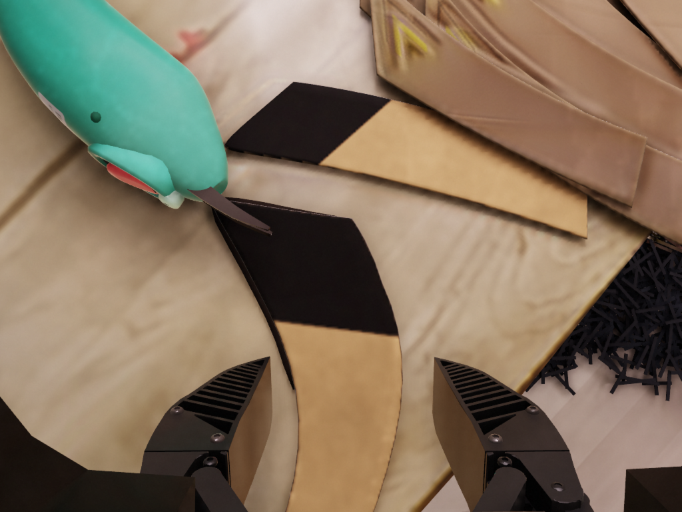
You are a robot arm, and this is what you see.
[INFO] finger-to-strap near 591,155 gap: 14 centimeters
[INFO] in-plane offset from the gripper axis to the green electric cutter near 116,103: left: 9 centimeters; up: 11 centimeters
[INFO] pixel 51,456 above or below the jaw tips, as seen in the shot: below
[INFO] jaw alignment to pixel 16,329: left: 14 centimeters; up: 1 centimeter
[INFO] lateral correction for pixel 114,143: left
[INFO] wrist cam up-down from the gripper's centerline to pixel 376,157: up: 8 centimeters
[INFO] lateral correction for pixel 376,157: right: 1 centimeter
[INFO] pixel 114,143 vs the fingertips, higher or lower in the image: higher
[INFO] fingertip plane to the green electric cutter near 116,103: 2 centimeters
